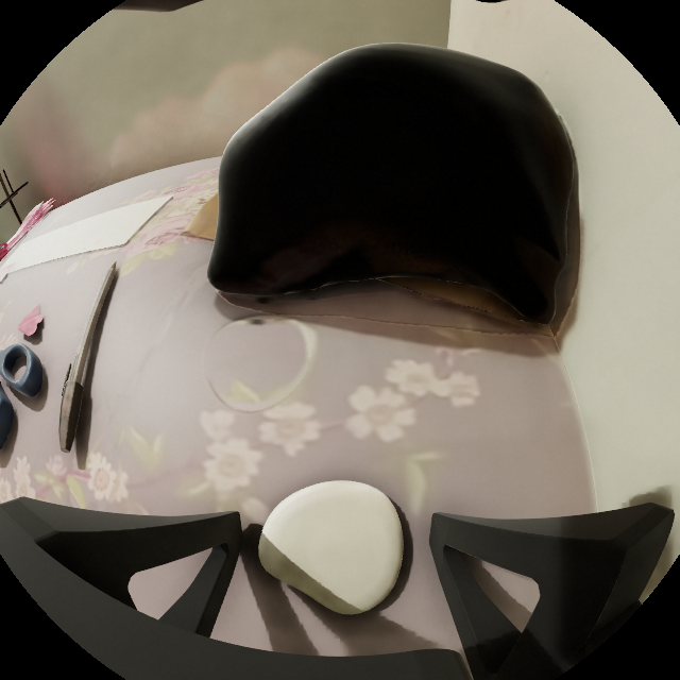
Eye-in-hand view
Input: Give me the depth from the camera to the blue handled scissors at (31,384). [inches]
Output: 4 inches
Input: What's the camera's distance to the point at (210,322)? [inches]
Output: 6 inches
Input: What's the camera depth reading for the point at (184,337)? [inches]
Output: 5 inches
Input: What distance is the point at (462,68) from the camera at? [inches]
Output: 3 inches
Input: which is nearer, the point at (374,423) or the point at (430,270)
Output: The point at (374,423)
